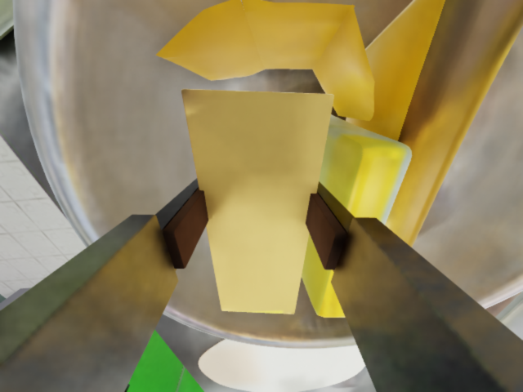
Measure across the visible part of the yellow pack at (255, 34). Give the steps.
Physical size ≈ 6.2 cm
Opposite edges: (193, 18), (370, 66)
Size in the image = √((370 − 193)² + (66 − 18)²) = 183 px
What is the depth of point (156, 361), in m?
1.173
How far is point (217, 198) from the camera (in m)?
0.066
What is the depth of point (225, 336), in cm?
13.5
